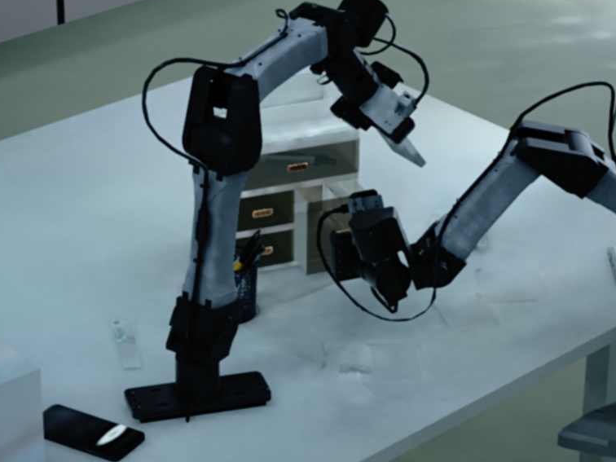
Find the distance between the spot at pixel (208, 342) and the camera.
a) 2.12m
b) 4.94m
c) 3.24m
Answer:
c) 3.24m
Find the distance between the spot at pixel (363, 228) and the camera.
a) 3.39m
b) 2.01m
Answer:
a) 3.39m
Find the distance between the black phone at (57, 421) and the camera.
a) 3.24m
b) 1.70m
Answer:
a) 3.24m
